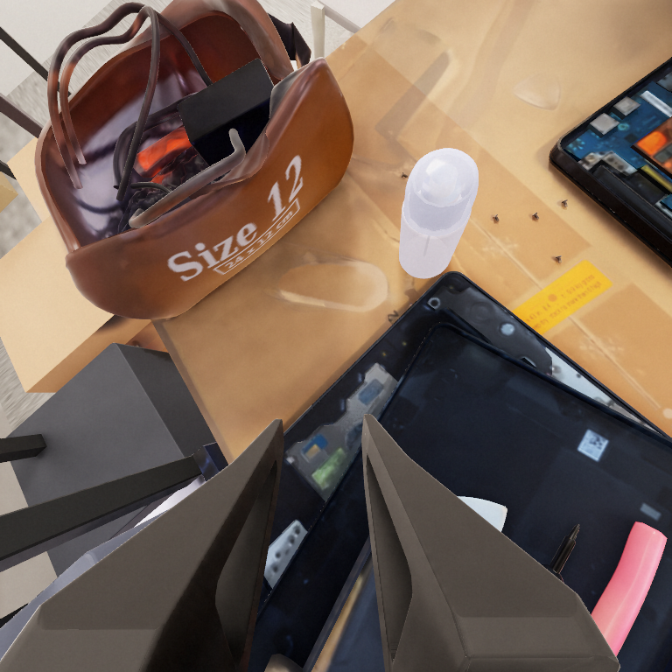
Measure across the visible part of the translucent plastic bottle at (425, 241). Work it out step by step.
Real size ≈ 3.7 cm
Edges: (400, 238), (456, 245)
Size in the image = √((456 - 400)² + (245 - 238)²) = 56 px
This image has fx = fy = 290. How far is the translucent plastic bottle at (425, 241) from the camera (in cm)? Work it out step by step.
Distance = focal length × real size / size in the image = 290 × 3.7 / 56 = 19.2 cm
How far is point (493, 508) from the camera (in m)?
0.179
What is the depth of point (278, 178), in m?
0.184
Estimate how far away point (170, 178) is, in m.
0.251
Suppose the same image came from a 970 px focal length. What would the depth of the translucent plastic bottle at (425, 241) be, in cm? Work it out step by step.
Distance = focal length × real size / size in the image = 970 × 3.7 / 56 = 64.1 cm
